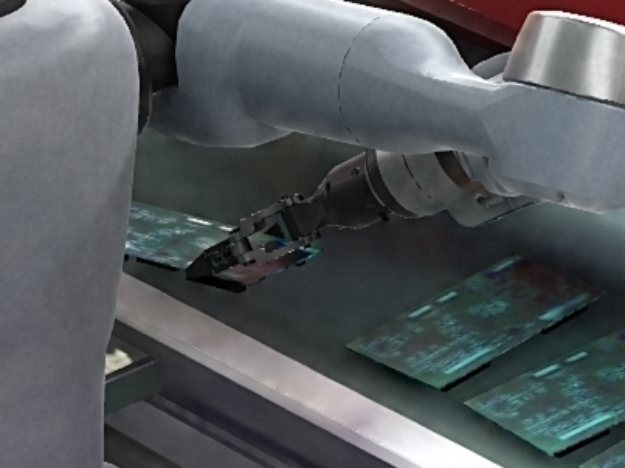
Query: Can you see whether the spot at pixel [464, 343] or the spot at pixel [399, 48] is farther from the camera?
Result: the spot at pixel [464, 343]
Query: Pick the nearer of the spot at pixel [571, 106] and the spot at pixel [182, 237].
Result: the spot at pixel [571, 106]
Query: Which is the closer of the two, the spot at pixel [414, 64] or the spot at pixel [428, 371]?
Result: the spot at pixel [414, 64]
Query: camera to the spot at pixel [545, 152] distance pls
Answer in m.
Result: 2.13 m
